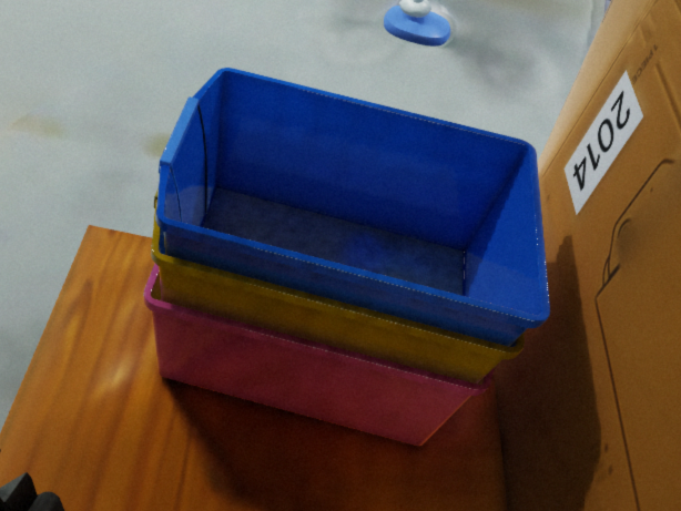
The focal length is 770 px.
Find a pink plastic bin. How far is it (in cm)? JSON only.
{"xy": [357, 385], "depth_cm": 71.4}
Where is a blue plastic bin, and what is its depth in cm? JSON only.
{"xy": [272, 181], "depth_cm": 82.4}
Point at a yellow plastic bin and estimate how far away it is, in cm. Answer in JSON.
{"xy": [403, 333], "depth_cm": 64.0}
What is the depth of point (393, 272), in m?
0.79
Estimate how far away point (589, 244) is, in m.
0.70
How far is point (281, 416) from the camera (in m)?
0.78
